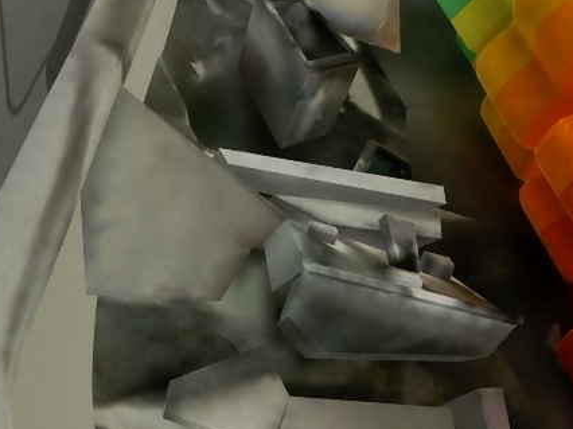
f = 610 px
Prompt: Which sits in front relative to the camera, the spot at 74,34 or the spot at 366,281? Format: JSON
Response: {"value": "spot at 366,281"}

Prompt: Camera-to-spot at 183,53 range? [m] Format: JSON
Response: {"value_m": 0.213}

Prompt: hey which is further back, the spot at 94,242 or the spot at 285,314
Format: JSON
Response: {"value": "spot at 94,242"}

